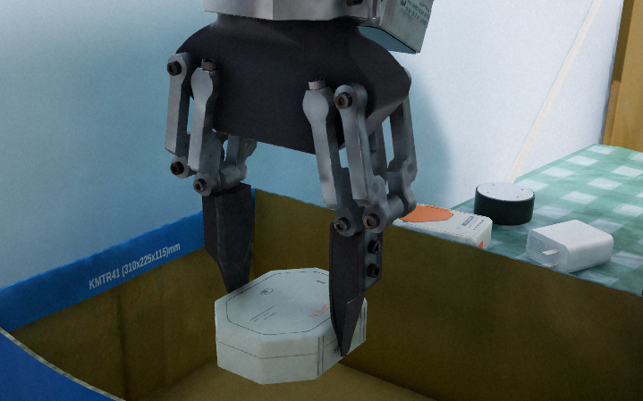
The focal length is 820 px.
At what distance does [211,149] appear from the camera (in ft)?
1.070

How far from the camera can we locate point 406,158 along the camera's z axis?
11.94 inches

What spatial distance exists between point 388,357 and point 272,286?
216 millimetres

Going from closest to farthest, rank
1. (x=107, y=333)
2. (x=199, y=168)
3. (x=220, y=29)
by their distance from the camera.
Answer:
1. (x=220, y=29)
2. (x=199, y=168)
3. (x=107, y=333)

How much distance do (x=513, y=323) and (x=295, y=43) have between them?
276 mm

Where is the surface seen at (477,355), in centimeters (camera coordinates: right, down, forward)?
(9.8, 9.8, 51.3)

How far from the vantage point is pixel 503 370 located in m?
0.504

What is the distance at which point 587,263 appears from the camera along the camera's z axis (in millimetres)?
741

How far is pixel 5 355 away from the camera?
0.390 meters

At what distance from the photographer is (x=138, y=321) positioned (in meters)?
0.510

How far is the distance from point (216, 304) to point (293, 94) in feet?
0.332

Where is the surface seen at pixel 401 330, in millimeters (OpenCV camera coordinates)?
(53, 87, 542)

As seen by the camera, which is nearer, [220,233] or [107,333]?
[220,233]

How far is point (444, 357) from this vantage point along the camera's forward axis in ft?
1.730

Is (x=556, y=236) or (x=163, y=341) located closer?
(x=163, y=341)

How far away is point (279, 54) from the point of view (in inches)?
11.50

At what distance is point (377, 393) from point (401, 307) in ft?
0.201
